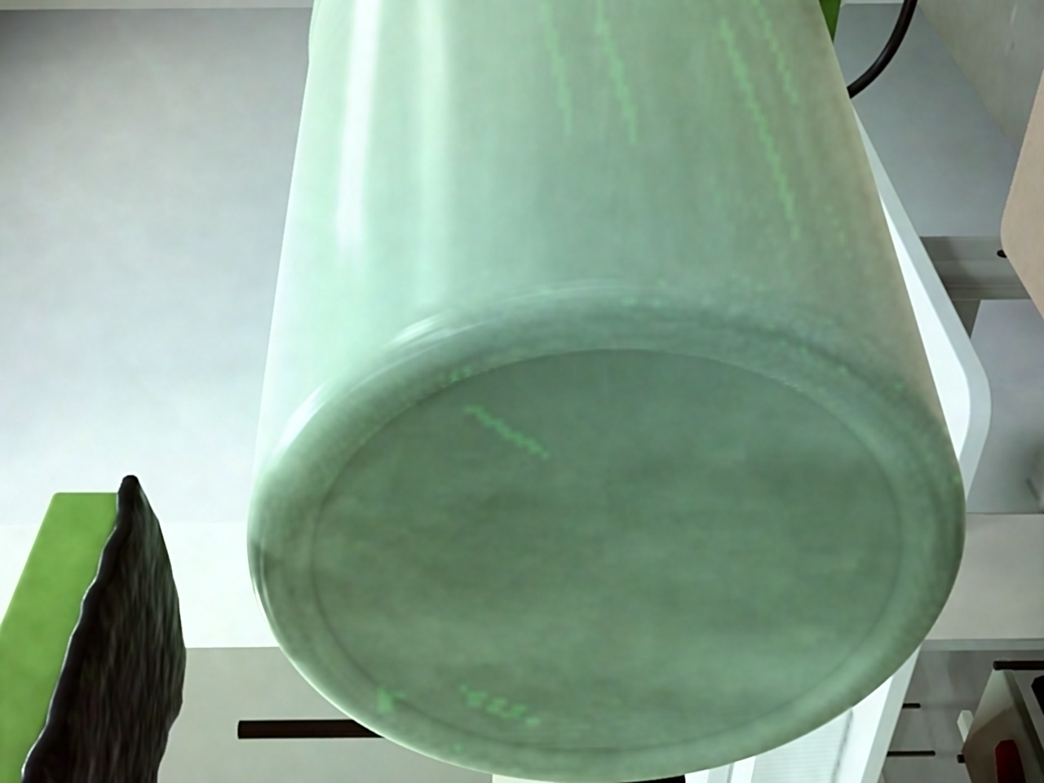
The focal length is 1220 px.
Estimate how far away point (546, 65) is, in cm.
11.8
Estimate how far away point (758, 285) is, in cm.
9.6
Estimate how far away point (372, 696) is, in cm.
12.4
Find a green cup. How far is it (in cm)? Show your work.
Position in the image: (555, 403)
Edges: (263, 391), (937, 391)
Apparent span = 937 - 263 = 674 px
Actual span: about 5.8 cm
Depth = focal length * actual span / apparent span = 1220 * 5.8 / 674 = 10.5 cm
